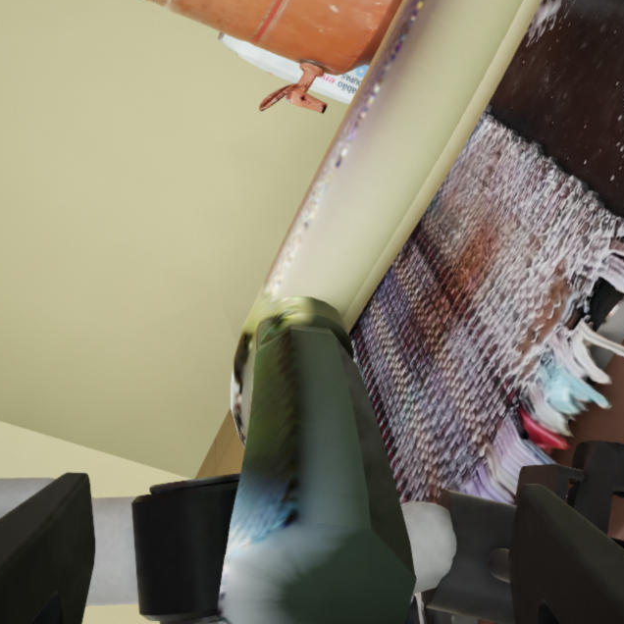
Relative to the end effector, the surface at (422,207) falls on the right.
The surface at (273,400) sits 0.02 meters from the gripper's fingertips.
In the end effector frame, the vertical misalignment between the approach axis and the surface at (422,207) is 0.02 meters up.
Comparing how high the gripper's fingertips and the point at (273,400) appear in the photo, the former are lower.
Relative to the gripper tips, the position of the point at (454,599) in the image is lower.
